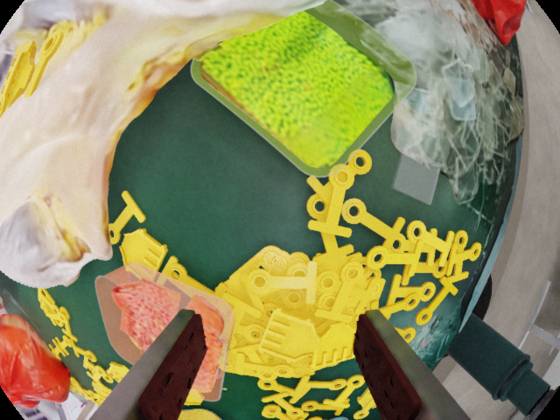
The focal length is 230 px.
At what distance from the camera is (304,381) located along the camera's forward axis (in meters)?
0.181

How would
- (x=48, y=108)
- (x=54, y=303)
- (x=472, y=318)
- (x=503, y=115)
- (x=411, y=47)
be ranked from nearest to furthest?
(x=48, y=108) → (x=411, y=47) → (x=503, y=115) → (x=54, y=303) → (x=472, y=318)

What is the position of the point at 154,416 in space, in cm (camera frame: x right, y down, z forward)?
(-2.6, 4.3, 2.8)

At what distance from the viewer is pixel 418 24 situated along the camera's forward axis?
0.426ft

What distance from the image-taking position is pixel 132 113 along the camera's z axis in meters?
0.143

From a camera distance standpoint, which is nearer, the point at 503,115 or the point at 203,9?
the point at 203,9

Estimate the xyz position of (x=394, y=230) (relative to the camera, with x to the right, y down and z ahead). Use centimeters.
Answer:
(9.3, 1.7, 16.9)

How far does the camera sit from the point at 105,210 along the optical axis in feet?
0.457

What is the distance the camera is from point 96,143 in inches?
4.82

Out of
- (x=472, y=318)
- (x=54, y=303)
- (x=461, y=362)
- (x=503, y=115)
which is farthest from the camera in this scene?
(x=472, y=318)

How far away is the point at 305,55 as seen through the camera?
153 millimetres

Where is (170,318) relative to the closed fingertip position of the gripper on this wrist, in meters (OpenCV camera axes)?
(-0.096, 0.052, 0.100)

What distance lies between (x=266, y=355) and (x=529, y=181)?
190.6cm

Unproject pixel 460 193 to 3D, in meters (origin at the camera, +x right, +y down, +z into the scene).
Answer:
(0.175, -0.016, 0.172)

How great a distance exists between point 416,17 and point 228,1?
179 millimetres

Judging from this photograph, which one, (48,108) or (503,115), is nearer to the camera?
(48,108)

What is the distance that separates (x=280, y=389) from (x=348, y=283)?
0.467 feet

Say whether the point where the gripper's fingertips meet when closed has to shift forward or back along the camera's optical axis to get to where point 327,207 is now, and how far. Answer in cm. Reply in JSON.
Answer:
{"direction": "forward", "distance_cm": 10.4}

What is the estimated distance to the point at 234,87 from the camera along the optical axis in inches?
5.85

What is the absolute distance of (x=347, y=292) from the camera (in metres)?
0.172

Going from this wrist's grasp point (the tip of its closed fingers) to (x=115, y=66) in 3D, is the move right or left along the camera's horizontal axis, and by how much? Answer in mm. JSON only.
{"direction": "left", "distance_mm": 92}

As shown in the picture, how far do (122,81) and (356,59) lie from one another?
0.180 meters

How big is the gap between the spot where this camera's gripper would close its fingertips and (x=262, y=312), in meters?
0.117

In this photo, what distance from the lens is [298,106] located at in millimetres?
157

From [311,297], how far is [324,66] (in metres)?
0.184

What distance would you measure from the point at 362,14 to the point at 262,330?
291 millimetres

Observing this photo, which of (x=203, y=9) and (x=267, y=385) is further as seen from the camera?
(x=267, y=385)
